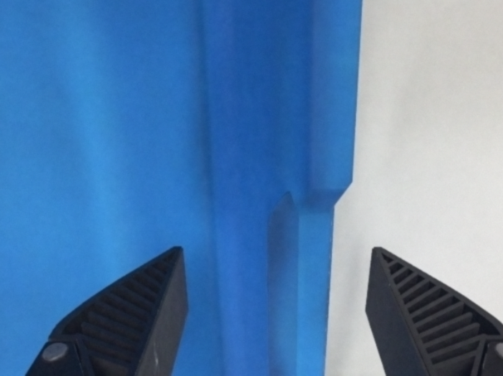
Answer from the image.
* **point (11,234) side relative to gripper (left/right):** left
* **lateral correction for point (17,300):** left by 11 centimetres
* **distance from camera to point (82,175):** 16 centimetres
* **jaw tips to point (17,300) forward along the approach axis:** 2 centimetres
* **tool tip to point (11,234) along axis:** 2 centimetres
* **point (82,175) left-right relation to gripper:** left
